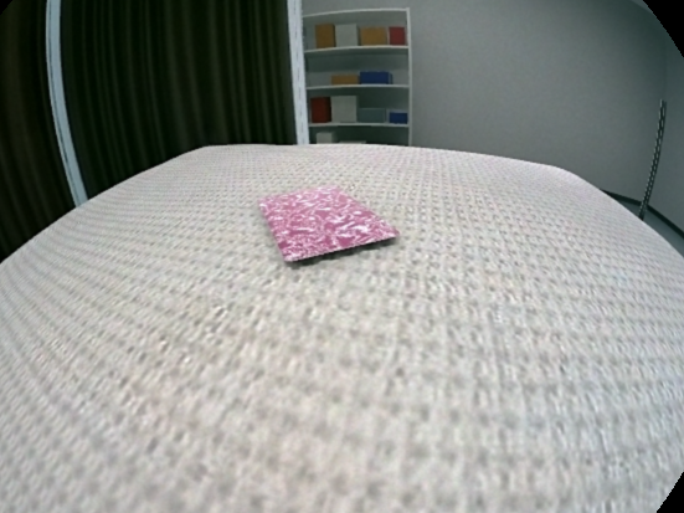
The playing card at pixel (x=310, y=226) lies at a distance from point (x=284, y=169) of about 14.5 centimetres.
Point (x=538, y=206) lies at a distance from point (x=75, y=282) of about 30.7 centimetres.
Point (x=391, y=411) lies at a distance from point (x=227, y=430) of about 4.1 centimetres.
